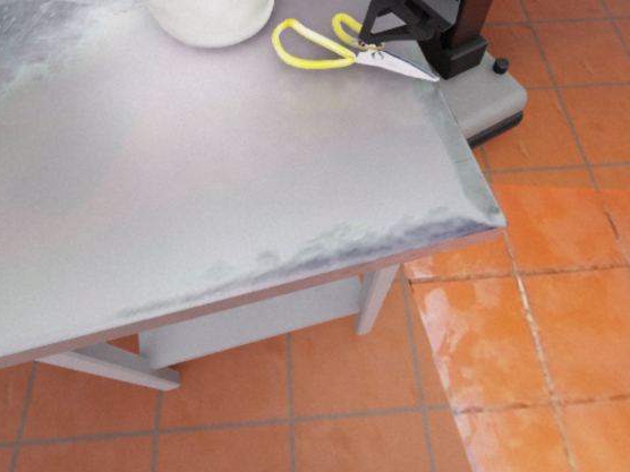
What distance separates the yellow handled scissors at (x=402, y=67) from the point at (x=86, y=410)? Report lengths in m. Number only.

1.052

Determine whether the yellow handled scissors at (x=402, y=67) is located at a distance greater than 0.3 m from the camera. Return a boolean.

true

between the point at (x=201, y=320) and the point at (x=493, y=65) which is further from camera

point at (x=493, y=65)

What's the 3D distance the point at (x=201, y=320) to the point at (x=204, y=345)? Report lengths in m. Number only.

0.050

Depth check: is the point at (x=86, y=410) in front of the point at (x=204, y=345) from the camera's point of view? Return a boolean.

false

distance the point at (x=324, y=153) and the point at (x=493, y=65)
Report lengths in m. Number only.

0.970

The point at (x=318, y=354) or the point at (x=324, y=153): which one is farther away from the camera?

point at (x=318, y=354)

